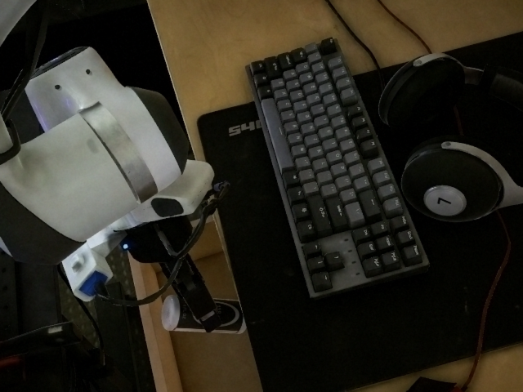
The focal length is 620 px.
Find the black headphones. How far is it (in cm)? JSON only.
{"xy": [448, 191], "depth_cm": 65.6}
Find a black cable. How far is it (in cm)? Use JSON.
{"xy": [369, 53], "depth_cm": 86.5}
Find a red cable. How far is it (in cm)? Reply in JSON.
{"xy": [480, 340], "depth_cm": 63.6}
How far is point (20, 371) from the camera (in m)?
0.695
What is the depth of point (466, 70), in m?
0.770
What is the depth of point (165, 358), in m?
0.753
